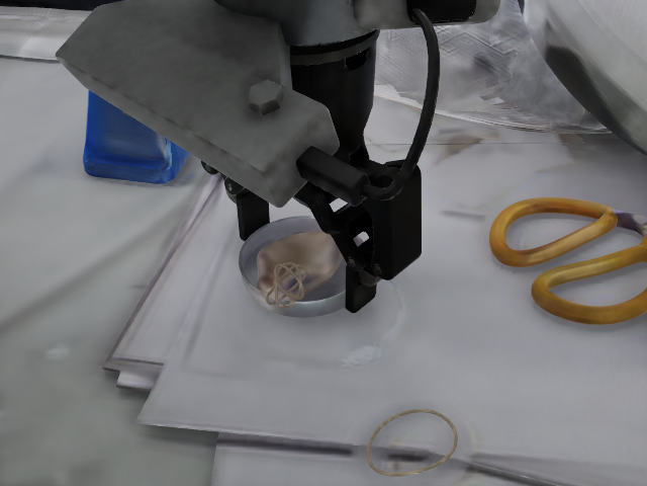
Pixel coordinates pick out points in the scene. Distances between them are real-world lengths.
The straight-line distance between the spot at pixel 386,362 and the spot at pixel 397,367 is 0.7 cm.
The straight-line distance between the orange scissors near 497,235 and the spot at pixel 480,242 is 1.5 cm.
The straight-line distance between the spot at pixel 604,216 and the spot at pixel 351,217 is 19.5 cm.
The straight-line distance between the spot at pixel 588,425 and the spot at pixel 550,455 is 2.9 cm.
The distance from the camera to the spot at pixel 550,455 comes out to 35.5 cm.
